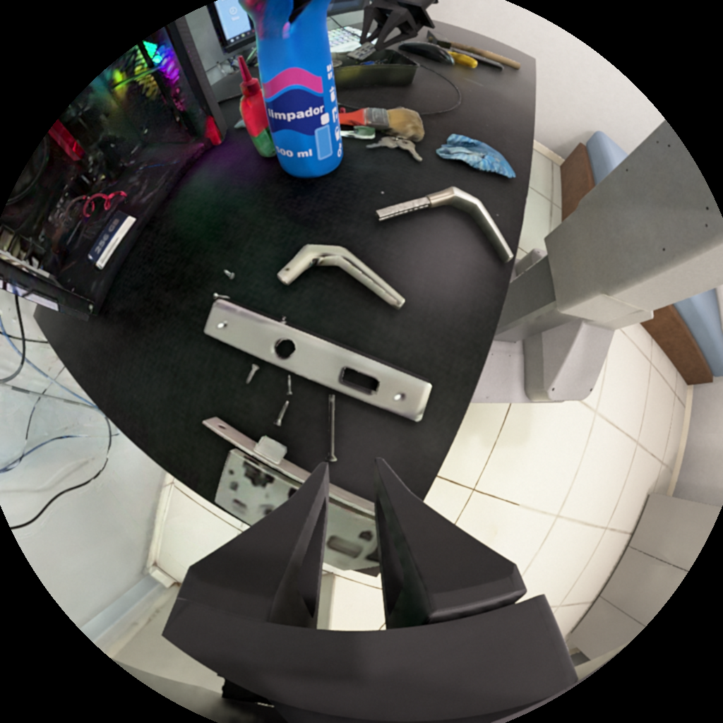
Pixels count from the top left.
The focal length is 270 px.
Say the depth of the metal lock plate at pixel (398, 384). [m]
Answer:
0.191m
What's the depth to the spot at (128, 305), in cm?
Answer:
19.9cm
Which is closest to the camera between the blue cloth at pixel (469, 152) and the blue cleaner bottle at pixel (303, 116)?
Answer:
the blue cleaner bottle
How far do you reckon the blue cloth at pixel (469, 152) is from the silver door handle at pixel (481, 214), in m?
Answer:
0.109m
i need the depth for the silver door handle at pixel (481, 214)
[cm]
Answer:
20.7cm
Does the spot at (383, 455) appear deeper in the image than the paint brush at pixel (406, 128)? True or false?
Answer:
false
